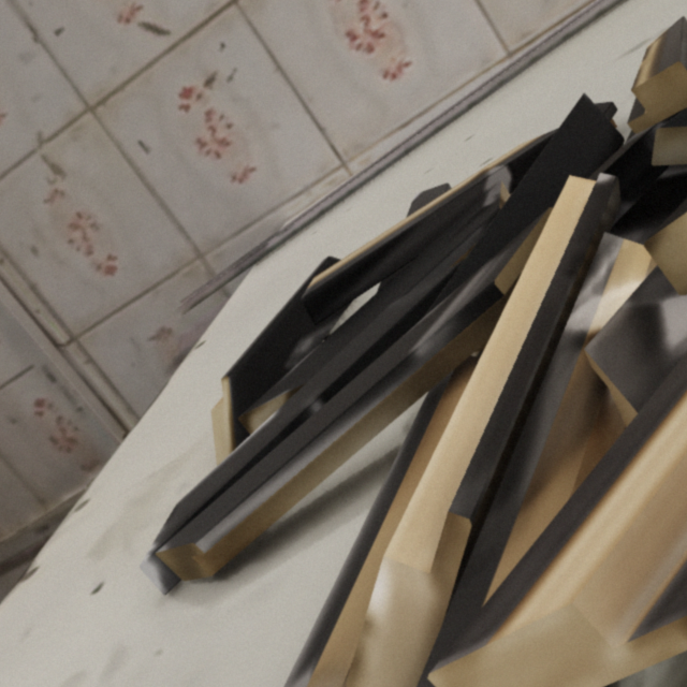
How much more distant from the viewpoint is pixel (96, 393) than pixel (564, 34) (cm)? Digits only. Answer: 25.1
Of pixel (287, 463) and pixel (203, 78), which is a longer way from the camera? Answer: pixel (203, 78)
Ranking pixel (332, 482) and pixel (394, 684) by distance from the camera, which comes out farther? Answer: pixel (332, 482)
